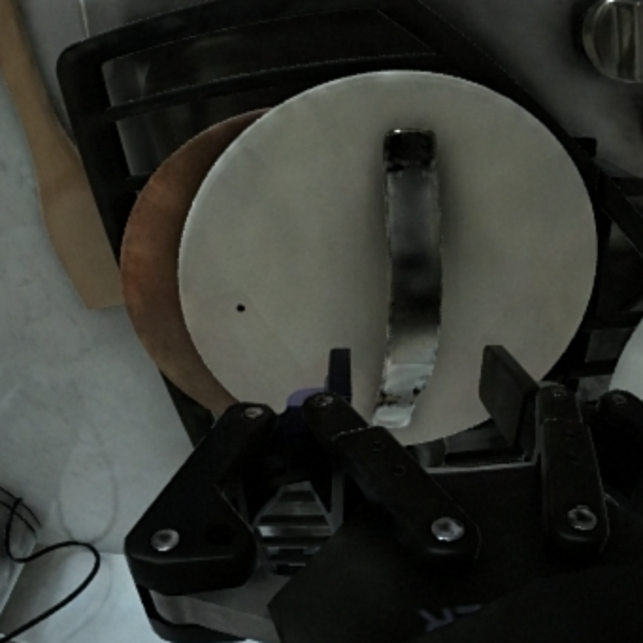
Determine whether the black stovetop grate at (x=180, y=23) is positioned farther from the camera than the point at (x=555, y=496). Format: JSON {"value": true}
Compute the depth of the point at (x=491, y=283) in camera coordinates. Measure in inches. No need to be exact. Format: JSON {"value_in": 8}
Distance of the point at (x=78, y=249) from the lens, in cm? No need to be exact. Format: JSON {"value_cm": 27}
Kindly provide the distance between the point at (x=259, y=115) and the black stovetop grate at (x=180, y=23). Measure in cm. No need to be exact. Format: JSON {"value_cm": 5}
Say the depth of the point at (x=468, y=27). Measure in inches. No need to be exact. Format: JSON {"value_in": 8}
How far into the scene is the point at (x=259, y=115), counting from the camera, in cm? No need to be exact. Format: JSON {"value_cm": 17}
